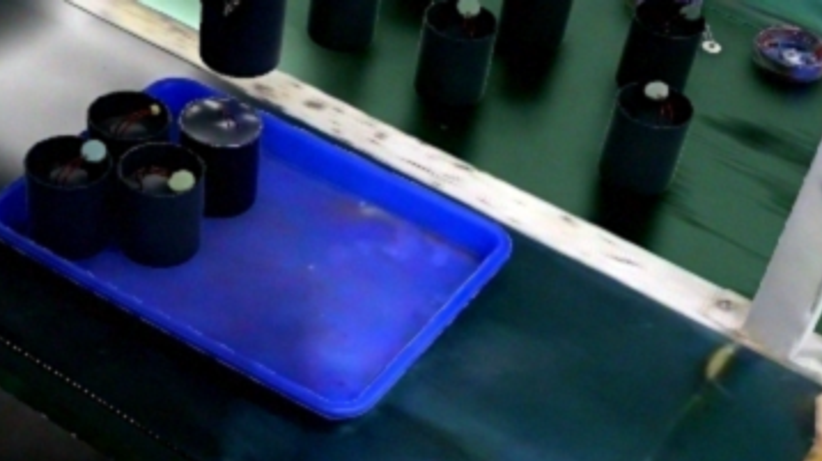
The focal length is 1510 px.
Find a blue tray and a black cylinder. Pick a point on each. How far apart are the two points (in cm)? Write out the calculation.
Blue tray: pixel (318, 228), depth ≈ 115.7 cm
Black cylinder: pixel (462, 58), depth ≈ 125.6 cm
Gap in the image plane ≈ 19.4 cm
Depth gap = 125.6 - 115.7 = 9.9 cm
Distance = sqrt(gap in the image plane^2 + depth gap^2) = sqrt(19.4^2 + 9.9^2) = 21.8 cm
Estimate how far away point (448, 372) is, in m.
1.063
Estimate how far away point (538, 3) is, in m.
1.328
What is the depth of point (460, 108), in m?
1.296
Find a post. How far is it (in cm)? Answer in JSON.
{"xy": [818, 255], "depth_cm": 103.8}
